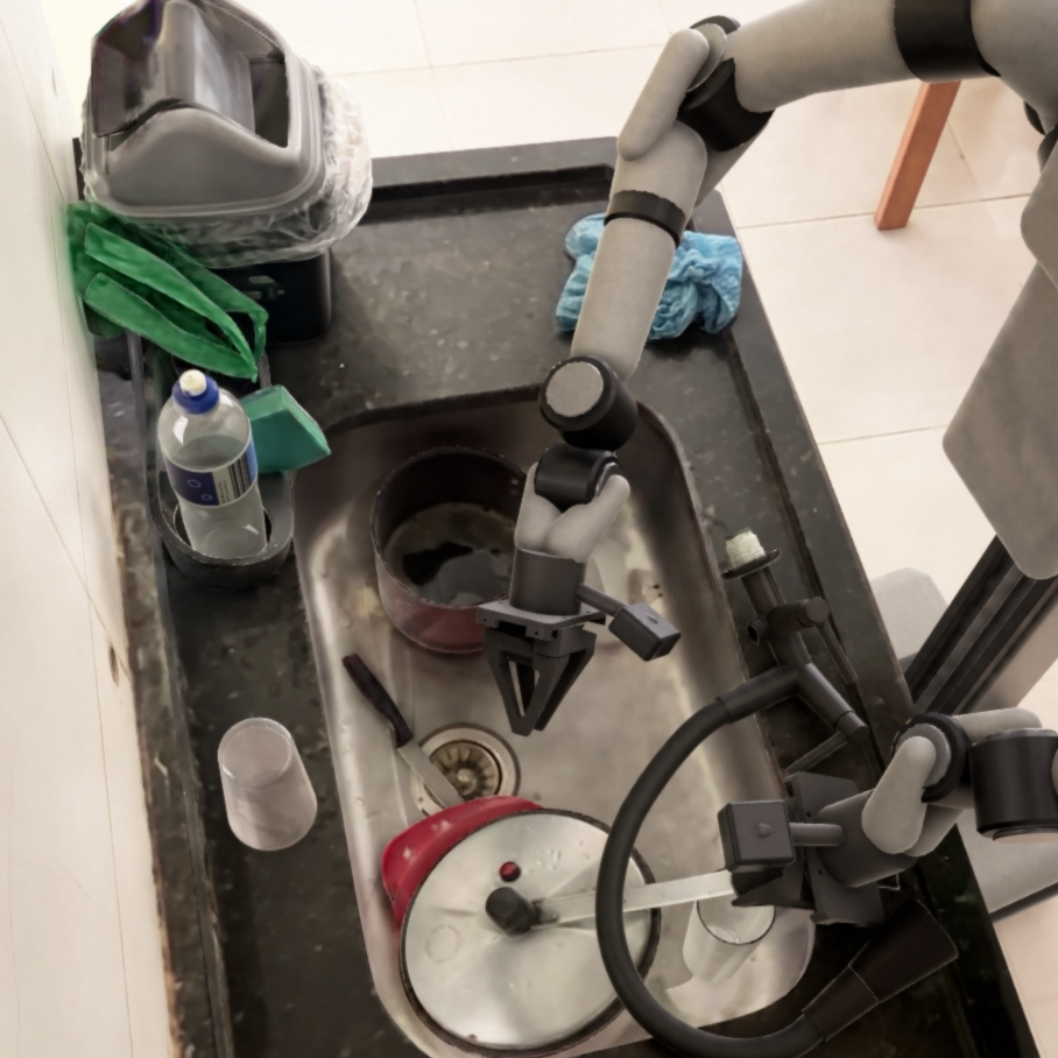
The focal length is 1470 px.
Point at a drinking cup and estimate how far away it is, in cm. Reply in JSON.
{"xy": [253, 769], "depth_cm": 92.6}
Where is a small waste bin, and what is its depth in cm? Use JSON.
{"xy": [169, 159], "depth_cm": 103.5}
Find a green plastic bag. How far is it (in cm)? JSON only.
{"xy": [149, 283], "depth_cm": 107.2}
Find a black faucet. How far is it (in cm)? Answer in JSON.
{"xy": [770, 611], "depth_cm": 110.8}
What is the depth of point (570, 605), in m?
1.125
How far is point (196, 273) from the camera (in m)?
1.115
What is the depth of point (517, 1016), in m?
1.060
